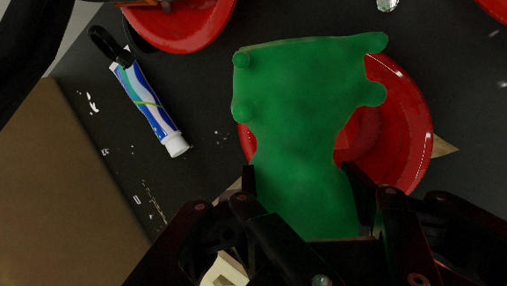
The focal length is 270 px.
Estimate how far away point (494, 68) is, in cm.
20.4
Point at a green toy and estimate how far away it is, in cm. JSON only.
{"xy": [288, 84], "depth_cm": 10.2}
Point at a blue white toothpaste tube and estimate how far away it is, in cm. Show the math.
Pixel: (162, 122)
Endpoints: (136, 106), (155, 92)
Size in the image = sqrt((155 - 136)**2 + (106 - 92)**2) = 24 px
True size ~ 3.4 cm
Depth = focal length * true size / size in the image = 270 * 3.4 / 24 = 38.2 cm
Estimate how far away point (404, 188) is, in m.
0.225
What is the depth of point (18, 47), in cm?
5.2
